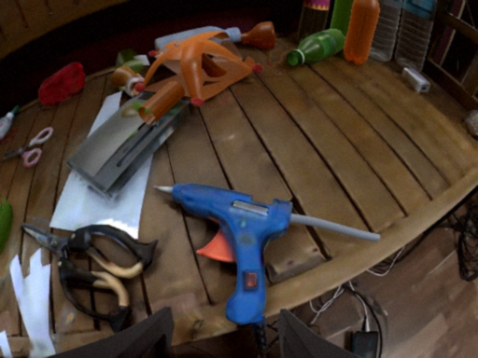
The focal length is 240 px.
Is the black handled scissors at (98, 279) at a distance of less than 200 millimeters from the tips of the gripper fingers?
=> Yes.
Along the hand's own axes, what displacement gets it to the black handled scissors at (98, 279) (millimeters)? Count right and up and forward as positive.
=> -111, -25, 55
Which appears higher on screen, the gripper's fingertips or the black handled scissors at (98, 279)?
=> The black handled scissors at (98, 279).
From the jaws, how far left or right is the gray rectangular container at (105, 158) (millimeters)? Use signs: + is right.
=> -135
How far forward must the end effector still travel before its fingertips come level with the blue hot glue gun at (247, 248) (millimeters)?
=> 63
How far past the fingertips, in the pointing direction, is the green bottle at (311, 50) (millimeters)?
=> 284
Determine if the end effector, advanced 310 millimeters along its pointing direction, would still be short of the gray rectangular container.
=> No.
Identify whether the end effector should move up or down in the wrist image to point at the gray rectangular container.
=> up
